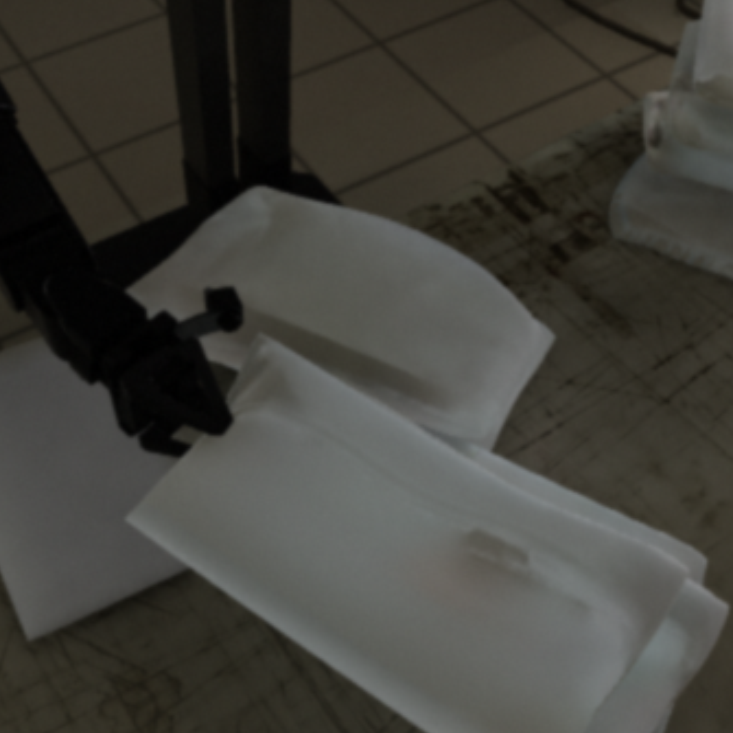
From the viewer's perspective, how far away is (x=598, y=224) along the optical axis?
1.138 metres

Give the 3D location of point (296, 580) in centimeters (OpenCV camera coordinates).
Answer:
(-4.9, 14.6, 60.0)

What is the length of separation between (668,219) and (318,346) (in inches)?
20.26

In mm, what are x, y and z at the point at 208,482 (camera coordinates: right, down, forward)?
(-112, 83, 625)

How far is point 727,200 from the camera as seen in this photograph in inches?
45.66

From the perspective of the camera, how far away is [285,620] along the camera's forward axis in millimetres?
595

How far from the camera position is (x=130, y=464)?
830 mm

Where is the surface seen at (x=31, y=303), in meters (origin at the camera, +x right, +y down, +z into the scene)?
(-0.269, -0.049, 0.713)

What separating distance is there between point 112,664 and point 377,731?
0.781ft

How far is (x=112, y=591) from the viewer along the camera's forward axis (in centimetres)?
76.4

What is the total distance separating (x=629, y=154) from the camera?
1.217 m

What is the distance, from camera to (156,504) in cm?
62.0

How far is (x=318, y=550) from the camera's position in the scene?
24.08 inches

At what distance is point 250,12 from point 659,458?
0.754m

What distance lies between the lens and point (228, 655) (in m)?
0.776
